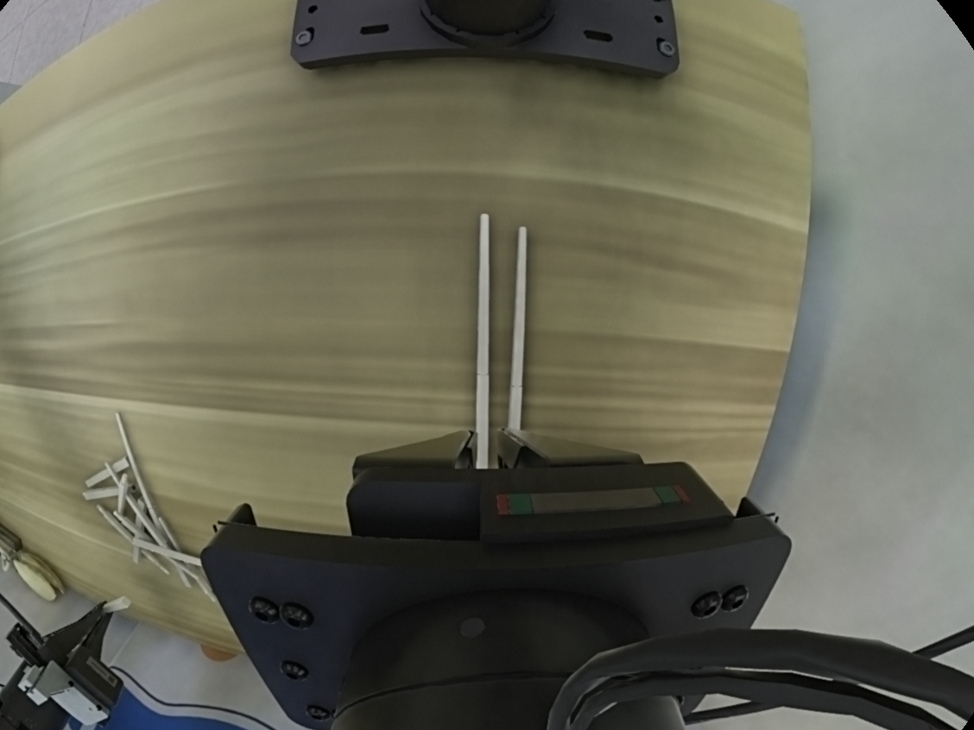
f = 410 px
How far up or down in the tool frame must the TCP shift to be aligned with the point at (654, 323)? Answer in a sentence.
For the arm to point straight at the point at (654, 323), its up/down shift in the gripper frame is 0.038 m up.
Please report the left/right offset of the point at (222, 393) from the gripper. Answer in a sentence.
The lateral shift required before the jaws line up with the point at (222, 393) is 0.163 m left.
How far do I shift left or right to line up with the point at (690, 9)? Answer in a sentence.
The lateral shift required before the jaws line up with the point at (690, 9) is 0.125 m right.
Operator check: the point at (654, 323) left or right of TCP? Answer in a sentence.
To bring the tool in line with the point at (654, 323), nudge it right.
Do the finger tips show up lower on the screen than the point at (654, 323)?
Yes.
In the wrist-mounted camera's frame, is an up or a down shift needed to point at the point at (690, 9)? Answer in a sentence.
From the wrist cam's viewpoint, getting the tool on the point at (690, 9) means going up.
